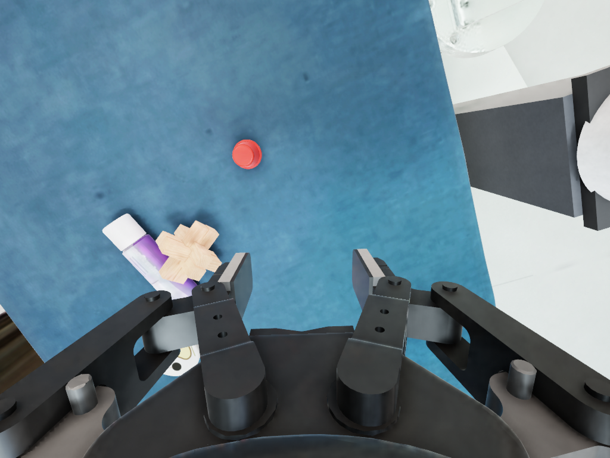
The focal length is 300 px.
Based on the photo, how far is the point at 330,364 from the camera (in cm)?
7.3

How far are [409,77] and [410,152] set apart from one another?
0.08 meters

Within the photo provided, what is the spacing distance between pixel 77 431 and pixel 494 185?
577 mm

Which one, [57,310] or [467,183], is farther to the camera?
[57,310]

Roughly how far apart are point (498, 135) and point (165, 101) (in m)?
0.45

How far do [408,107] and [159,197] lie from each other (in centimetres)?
29.7

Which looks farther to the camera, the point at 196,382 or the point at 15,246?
the point at 15,246

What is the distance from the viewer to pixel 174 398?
6.4 centimetres

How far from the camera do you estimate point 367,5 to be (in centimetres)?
28.9

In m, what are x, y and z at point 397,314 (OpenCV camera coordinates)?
(0.026, 0.024, 0.083)

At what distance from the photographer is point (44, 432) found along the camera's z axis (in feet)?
0.21

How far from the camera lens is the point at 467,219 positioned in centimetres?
35.2

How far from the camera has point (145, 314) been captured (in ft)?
0.31

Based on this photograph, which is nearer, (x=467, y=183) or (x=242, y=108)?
(x=242, y=108)

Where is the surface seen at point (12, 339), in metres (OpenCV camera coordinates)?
(-0.526, 0.198, 0.532)

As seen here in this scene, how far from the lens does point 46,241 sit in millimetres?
364

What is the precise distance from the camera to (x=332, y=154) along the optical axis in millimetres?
331
